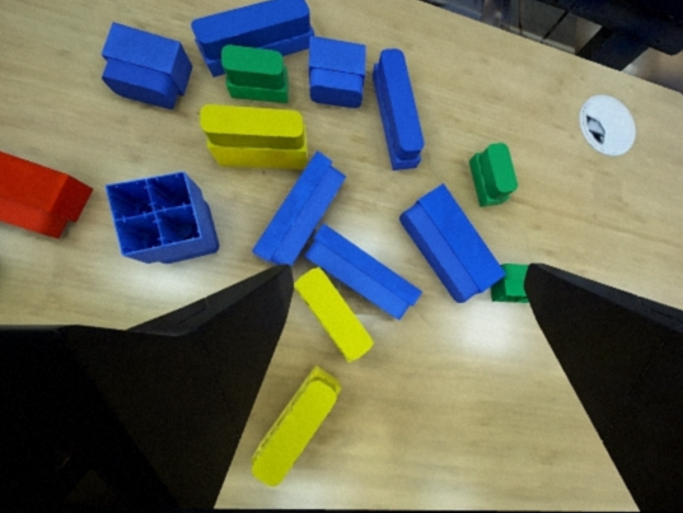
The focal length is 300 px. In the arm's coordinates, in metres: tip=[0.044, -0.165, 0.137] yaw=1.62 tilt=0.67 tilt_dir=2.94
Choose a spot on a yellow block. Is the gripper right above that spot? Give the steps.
Yellow block: at (302, 410)
Spot straight below the gripper: (350, 306)
Offset right in the picture ~ -0.048 m
Offset up in the picture ~ -0.094 m
Picture right, in the arm's axes = (cos(yaw), sin(yaw)) = (cos(1.62), sin(1.62)) = (-0.049, 0.999)
Picture up, in the arm's axes = (-sin(yaw), cos(yaw)) = (-0.999, -0.049)
Move = offset right * picture right + offset up * picture up = -0.048 * (-0.049, 0.999) + (-0.094) * (-0.999, -0.049) = (0.096, -0.043) m
New position = tip + move = (0.044, -0.165) + (0.096, -0.043) = (0.140, -0.208) m
Length of the move = sqrt(0.096**2 + (-0.043)**2) = 0.105 m
Lined up (within 0.02 m)? 0.105 >= 0.02, so no
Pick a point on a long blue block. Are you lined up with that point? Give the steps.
Long blue block: at (337, 253)
Spot straight below the gripper: (350, 306)
Offset right in the picture ~ -0.017 m
Offset up in the picture ~ 0.052 m
Picture right, in the arm's axes = (cos(yaw), sin(yaw)) = (cos(1.62), sin(1.62)) = (-0.049, 0.999)
Picture up, in the arm's axes = (-sin(yaw), cos(yaw)) = (-0.999, -0.049)
Move = offset right * picture right + offset up * picture up = -0.017 * (-0.049, 0.999) + 0.052 * (-0.999, -0.049) = (-0.051, -0.020) m
New position = tip + move = (0.044, -0.165) + (-0.051, -0.020) = (-0.007, -0.185) m
Length of the move = sqrt((-0.051)**2 + (-0.020)**2) = 0.055 m
Lined up (within 0.02 m)? 0.055 >= 0.02, so no
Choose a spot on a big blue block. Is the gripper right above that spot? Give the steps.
Big blue block: at (463, 264)
Spot straight below the gripper: (350, 306)
Offset right in the picture ~ 0.122 m
Offset up in the picture ~ 0.046 m
Picture right, in the arm's axes = (cos(yaw), sin(yaw)) = (cos(1.62), sin(1.62)) = (-0.049, 0.999)
Picture up, in the arm's axes = (-sin(yaw), cos(yaw)) = (-0.999, -0.049)
Move = offset right * picture right + offset up * picture up = 0.122 * (-0.049, 0.999) + 0.046 * (-0.999, -0.049) = (-0.052, 0.120) m
New position = tip + move = (0.044, -0.165) + (-0.052, 0.120) = (-0.008, -0.045) m
Length of the move = sqrt((-0.052)**2 + 0.120**2) = 0.131 m
Lined up (within 0.02 m)? 0.131 >= 0.02, so no
